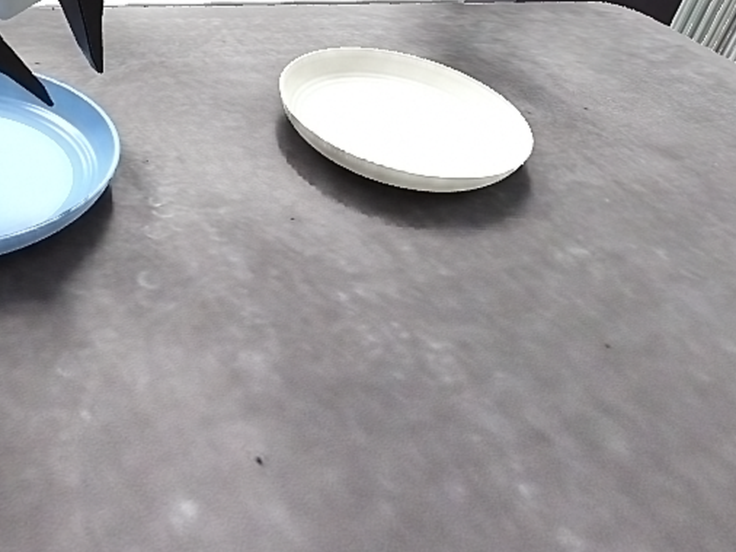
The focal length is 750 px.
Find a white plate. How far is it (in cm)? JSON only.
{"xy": [444, 130], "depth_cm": 60.4}
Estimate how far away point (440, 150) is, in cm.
57.4
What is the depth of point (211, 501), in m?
0.30
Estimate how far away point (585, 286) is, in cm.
47.6
